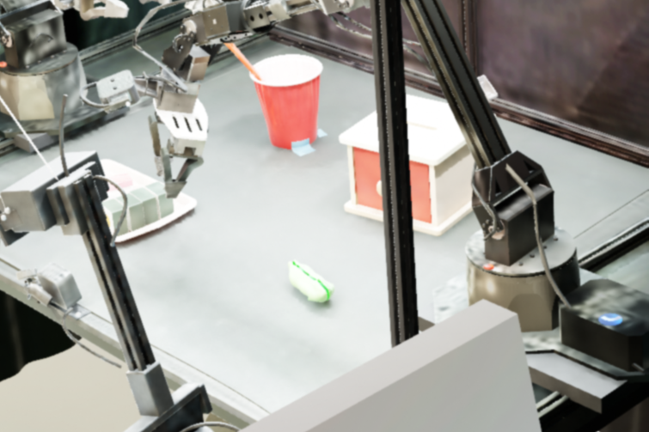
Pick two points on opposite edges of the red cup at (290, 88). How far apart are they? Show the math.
True span: about 12.9 cm
Edge pixels: (281, 55), (304, 139)
Span in pixels = sqrt((304 - 281)^2 + (139 - 55)^2) = 87 px
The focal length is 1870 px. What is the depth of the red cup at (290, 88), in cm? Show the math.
Depth = focal length * true span / span in pixels = 1870 * 12.9 / 87 = 277.3 cm
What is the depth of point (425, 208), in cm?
238.8
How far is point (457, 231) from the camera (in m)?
2.390
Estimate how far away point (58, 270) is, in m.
2.291
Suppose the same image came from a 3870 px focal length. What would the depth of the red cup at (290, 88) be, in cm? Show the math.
Depth = focal length * true span / span in pixels = 3870 * 12.9 / 87 = 573.8 cm
